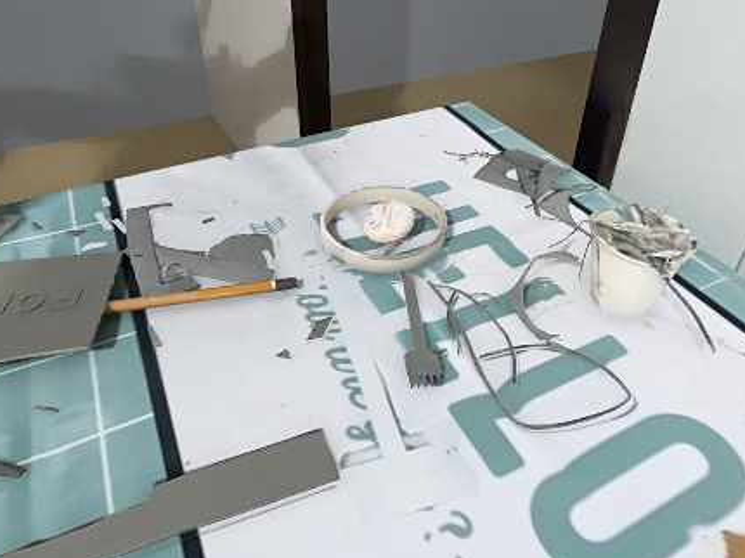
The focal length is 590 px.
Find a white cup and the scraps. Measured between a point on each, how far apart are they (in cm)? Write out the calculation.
White cup: at (619, 272), depth ~ 33.8 cm
Scraps: at (633, 240), depth ~ 34.7 cm
Offset in the image plane ~ 2.1 cm
Depth offset = 34.7 - 33.8 = 0.9 cm
Distance = sqrt(offset in the image plane**2 + depth offset**2) = sqrt(2.1**2 + 0.9**2) = 2.3 cm
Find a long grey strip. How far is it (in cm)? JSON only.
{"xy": [252, 491], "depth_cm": 25.8}
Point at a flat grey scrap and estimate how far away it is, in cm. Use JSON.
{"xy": [193, 266], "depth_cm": 38.1}
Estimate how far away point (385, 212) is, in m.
0.399
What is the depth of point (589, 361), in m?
0.330
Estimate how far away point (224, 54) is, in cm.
200.5
